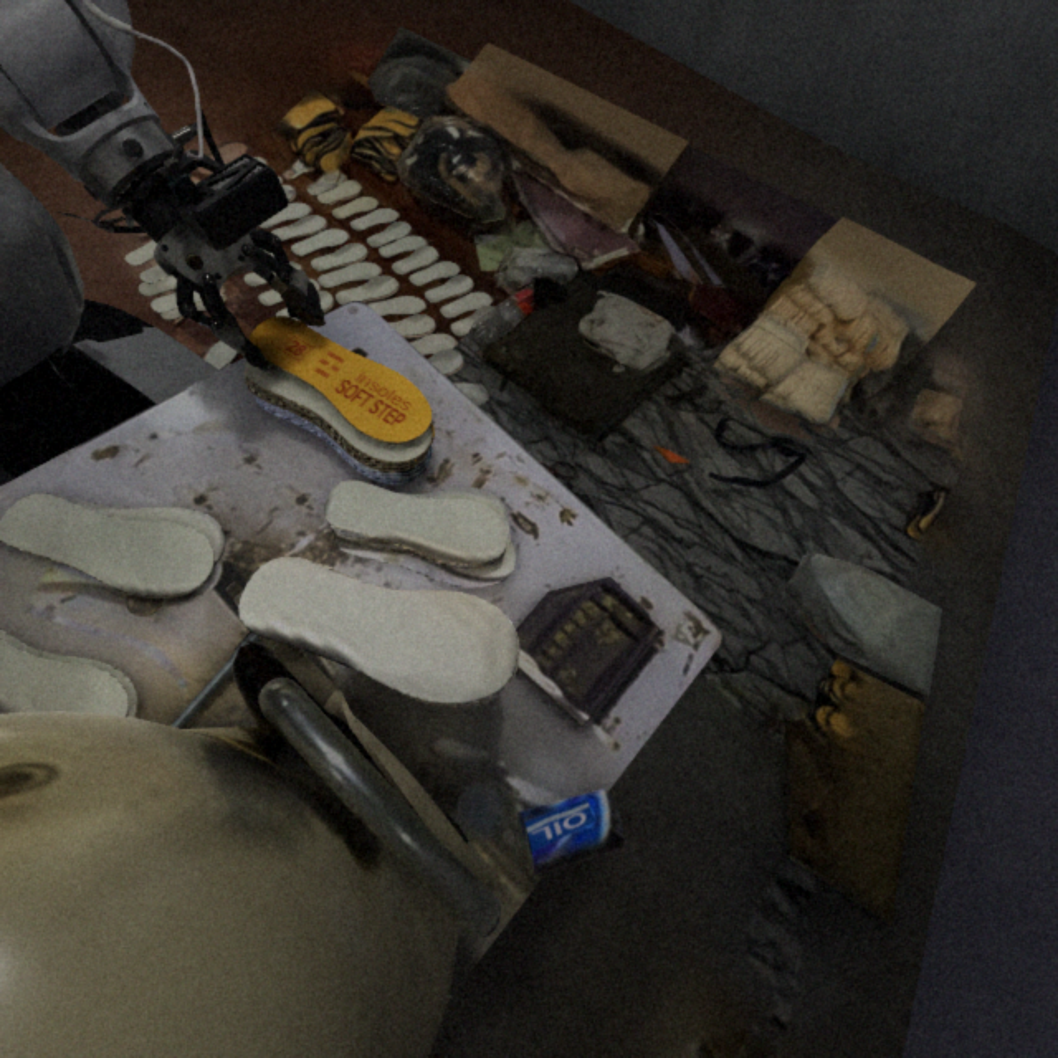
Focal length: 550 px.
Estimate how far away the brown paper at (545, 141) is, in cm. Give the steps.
Physical size ≈ 79.4 cm
Edges: (449, 93), (654, 195)
Size in the image = √((654 − 449)² + (195 − 93)²) = 229 px
Distance = focal length × physical size ÷ size in the image = 550 × 79.4 ÷ 229 = 190.7 cm
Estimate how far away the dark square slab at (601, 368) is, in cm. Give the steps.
Physical size ≈ 38.1 cm
Edges: (547, 308), (633, 403)
Size in the image = √((633 − 547)² + (403 − 308)²) = 128 px
Distance = focal length × physical size ÷ size in the image = 550 × 38.1 ÷ 128 = 163.7 cm
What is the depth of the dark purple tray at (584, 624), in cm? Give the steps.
Physical size ≈ 13.0 cm
Edges: (538, 689), (626, 592)
Size in the image = √((626 − 538)² + (689 − 592)²) = 131 px
Distance = focal length × physical size ÷ size in the image = 550 × 13.0 ÷ 131 = 54.6 cm
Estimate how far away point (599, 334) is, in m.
1.566
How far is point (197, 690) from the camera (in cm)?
45.7
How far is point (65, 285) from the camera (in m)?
0.604
